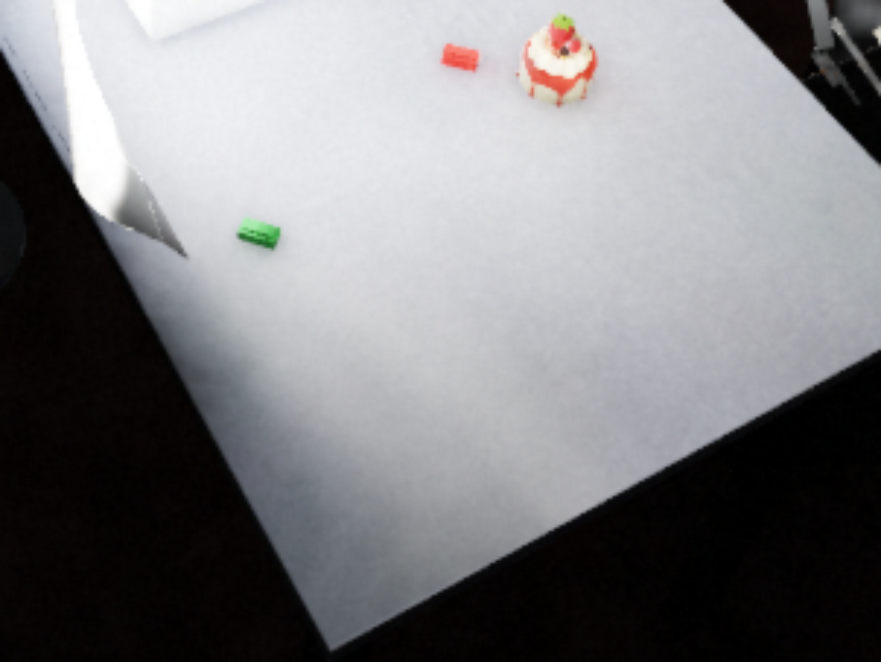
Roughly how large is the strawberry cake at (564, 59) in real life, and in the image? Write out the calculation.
Physical size ≈ 6.9 cm
Edges: (529, 96), (585, 39)
Size in pixels = sqrt((585 - 529)^2 + (96 - 39)^2) = 80 px
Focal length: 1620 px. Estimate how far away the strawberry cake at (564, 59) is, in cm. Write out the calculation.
Depth = focal length * physical size / size in pixels = 1620 * 6.9 / 80 = 139.7 cm
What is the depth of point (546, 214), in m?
1.333
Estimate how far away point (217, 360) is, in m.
1.225
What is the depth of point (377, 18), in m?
1.456
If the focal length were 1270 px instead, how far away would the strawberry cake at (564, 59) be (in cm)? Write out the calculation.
Depth = focal length * physical size / size in pixels = 1270 * 6.9 / 80 = 109.5 cm
